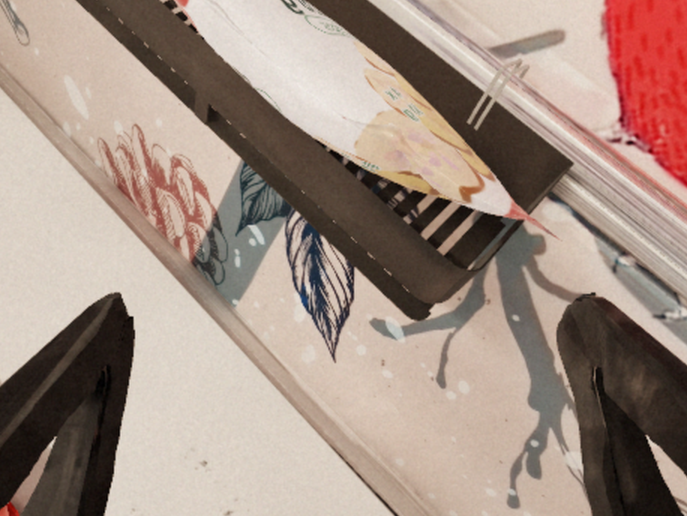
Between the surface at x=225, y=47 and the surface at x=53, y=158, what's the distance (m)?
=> Roughly 0.538 metres in a straight line.
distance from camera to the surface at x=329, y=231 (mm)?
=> About 302 millimetres from the camera.
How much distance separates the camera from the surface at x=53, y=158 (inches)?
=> It's about 25.0 inches away.
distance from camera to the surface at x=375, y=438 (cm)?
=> 60.0 centimetres, roughly.
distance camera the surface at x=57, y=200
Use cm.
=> It's about 59.9 centimetres away.
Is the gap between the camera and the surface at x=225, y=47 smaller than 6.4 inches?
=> no
